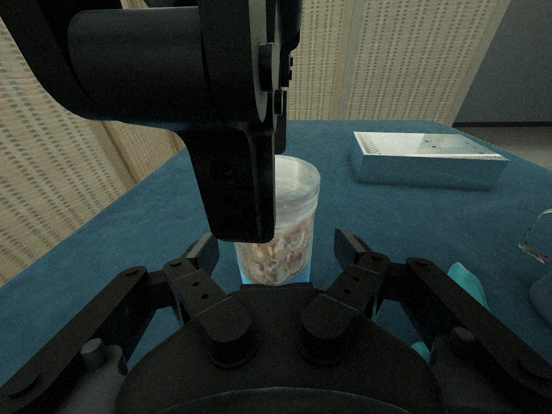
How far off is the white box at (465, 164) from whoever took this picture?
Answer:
27.6 centimetres
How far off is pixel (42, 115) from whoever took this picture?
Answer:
48.9 centimetres
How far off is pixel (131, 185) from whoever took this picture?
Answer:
70.6 centimetres
